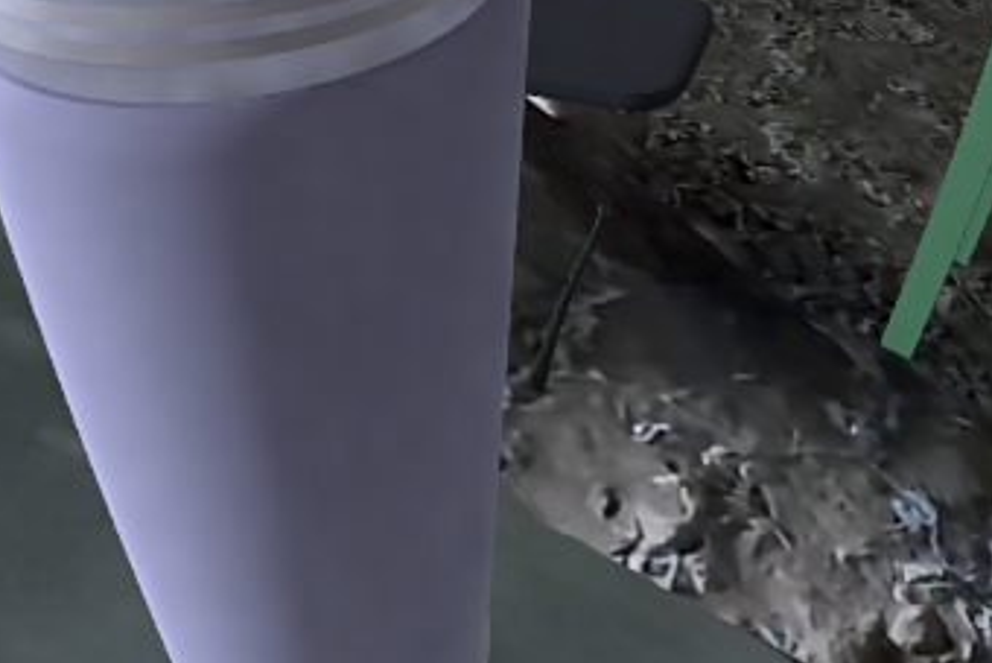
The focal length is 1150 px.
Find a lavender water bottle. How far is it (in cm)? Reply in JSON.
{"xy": [141, 18], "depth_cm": 9.3}
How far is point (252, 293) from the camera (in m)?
0.117
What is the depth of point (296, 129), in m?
0.103
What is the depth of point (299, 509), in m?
0.149
